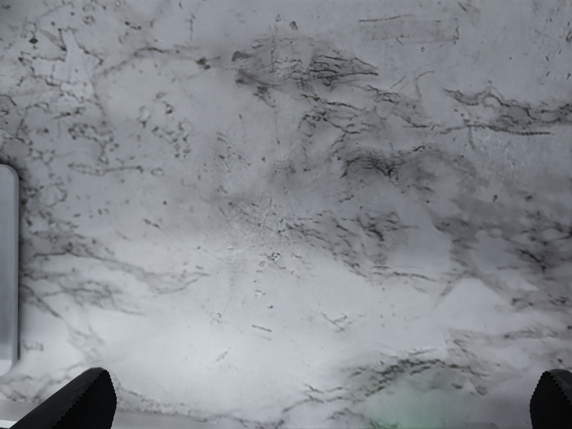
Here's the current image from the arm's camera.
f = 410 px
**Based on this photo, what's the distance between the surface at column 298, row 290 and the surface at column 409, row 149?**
Approximately 104mm.

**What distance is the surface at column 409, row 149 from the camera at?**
Approximately 240mm.

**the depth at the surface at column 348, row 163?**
Approximately 237mm.

